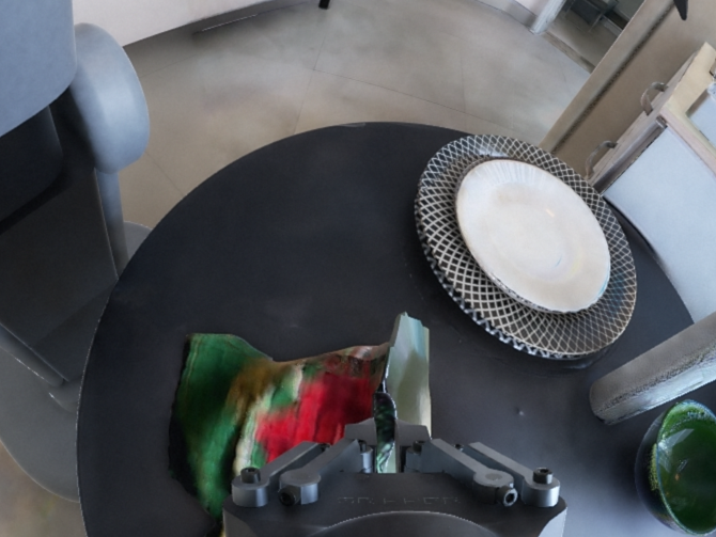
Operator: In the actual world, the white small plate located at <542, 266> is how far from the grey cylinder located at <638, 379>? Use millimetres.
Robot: Approximately 153 mm.
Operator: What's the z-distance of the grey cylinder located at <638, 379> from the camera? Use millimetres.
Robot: Somewhere near 360 mm.
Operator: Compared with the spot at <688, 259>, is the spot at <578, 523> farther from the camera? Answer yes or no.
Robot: No
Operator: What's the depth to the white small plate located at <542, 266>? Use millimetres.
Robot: About 463 mm.
